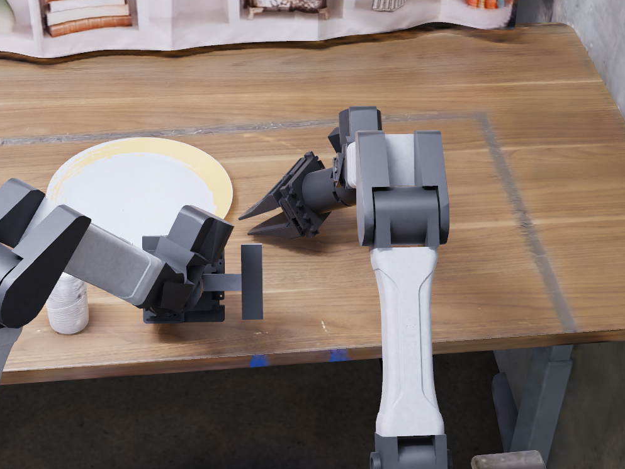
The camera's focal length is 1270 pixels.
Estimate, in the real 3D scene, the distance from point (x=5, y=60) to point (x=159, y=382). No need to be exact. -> 0.9 m
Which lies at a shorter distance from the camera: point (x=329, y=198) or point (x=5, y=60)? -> point (x=329, y=198)
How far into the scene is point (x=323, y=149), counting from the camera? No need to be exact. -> 1.9 m
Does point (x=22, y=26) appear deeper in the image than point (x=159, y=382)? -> no
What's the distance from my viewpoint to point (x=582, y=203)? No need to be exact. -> 1.8 m
